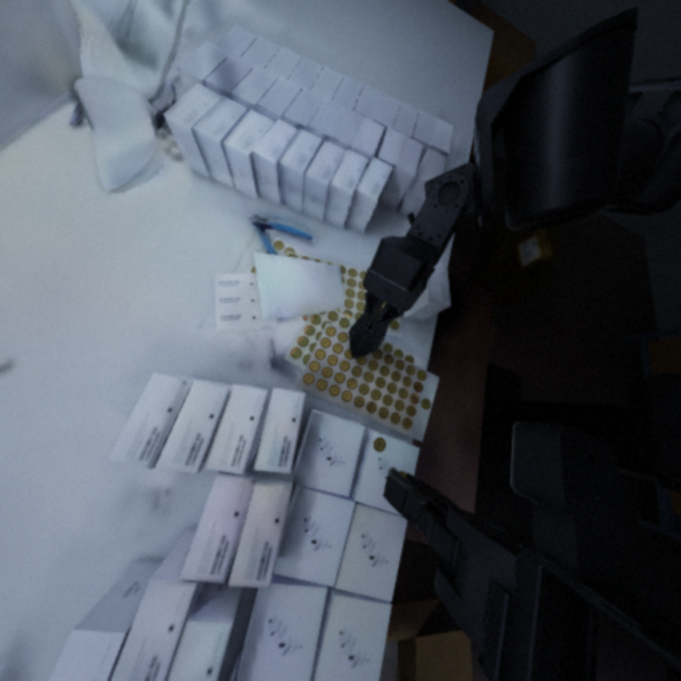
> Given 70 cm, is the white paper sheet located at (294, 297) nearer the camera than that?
Yes
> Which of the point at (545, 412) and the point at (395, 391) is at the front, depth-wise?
point at (395, 391)
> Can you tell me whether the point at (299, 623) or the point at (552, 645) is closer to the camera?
point at (552, 645)
